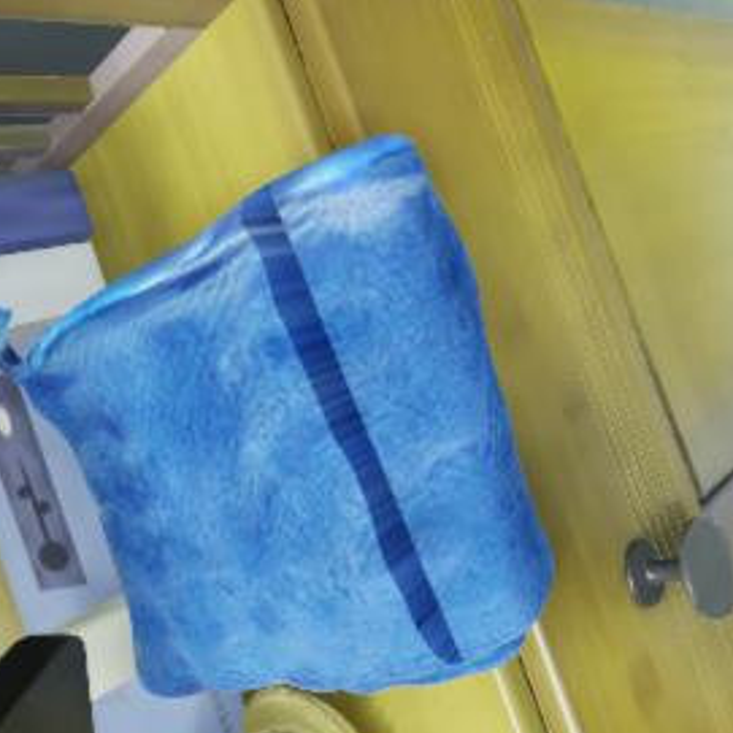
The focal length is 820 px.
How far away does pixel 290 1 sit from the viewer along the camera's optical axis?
0.318m

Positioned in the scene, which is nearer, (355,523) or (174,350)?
(355,523)

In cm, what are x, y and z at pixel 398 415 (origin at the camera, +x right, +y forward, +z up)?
(1.1, 25.3, -1.4)

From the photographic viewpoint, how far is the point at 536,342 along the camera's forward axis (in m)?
0.349

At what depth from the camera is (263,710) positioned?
417 mm

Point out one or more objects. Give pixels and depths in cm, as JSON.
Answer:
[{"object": "blue folded towel", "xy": [271, 534], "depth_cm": 28.6}]

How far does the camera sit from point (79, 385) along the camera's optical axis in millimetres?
330

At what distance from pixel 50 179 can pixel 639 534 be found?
1.126 ft

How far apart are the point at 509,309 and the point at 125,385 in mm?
153

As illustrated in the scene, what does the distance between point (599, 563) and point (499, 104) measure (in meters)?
0.211

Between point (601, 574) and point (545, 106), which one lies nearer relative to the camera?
point (601, 574)

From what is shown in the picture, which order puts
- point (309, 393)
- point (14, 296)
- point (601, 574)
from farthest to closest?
1. point (14, 296)
2. point (601, 574)
3. point (309, 393)

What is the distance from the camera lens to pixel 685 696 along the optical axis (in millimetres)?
357

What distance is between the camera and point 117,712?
0.495 metres

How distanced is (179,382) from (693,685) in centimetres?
25.9

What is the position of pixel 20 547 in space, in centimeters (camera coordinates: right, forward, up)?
(-20.4, 54.0, -10.6)

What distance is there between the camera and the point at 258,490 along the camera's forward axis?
0.942 ft

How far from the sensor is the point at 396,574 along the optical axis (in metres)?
0.260
